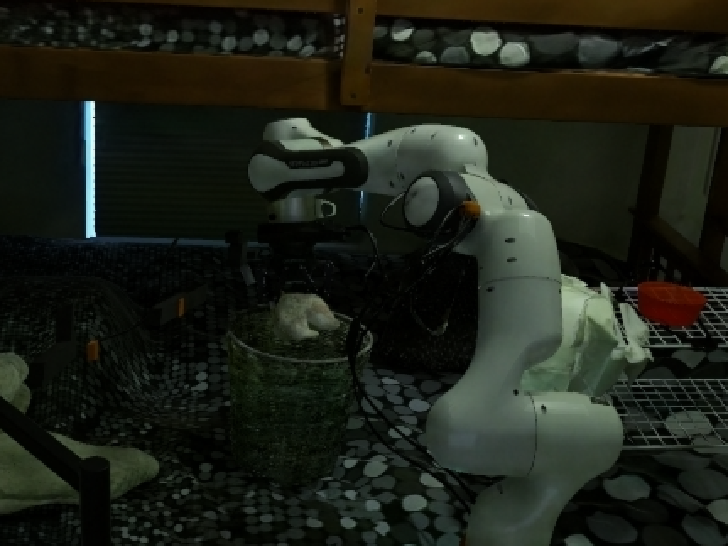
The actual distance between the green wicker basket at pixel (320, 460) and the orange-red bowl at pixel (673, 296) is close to 70 cm.
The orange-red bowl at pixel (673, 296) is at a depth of 209 cm.
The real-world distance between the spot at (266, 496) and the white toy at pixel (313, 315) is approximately 33 cm.
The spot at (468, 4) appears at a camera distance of 209 cm.
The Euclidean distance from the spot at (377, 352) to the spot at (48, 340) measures 76 cm.
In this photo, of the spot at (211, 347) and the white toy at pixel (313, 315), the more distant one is the spot at (211, 347).
